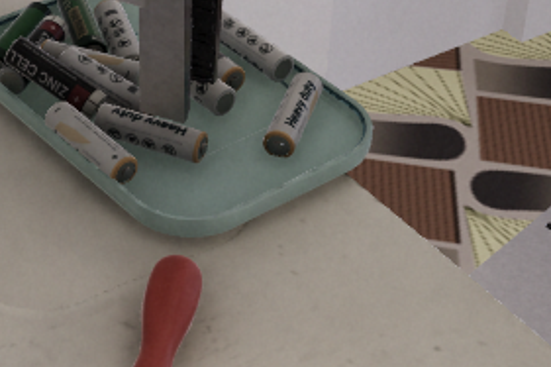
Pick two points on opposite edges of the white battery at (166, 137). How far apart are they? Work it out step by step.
Actual size: about 5.1 cm
Opposite edges: (96, 117), (207, 149)
Size in pixels = sqrt((207 - 96)^2 + (149 - 117)^2) = 116 px
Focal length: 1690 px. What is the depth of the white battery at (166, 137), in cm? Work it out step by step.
Distance = focal length * actual size / size in pixels = 1690 * 5.1 / 116 = 74.3 cm
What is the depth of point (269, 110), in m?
0.76
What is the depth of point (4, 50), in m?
0.78
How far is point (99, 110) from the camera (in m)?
0.74
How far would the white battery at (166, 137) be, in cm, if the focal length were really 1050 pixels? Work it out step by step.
Distance = focal length * actual size / size in pixels = 1050 * 5.1 / 116 = 46.2 cm
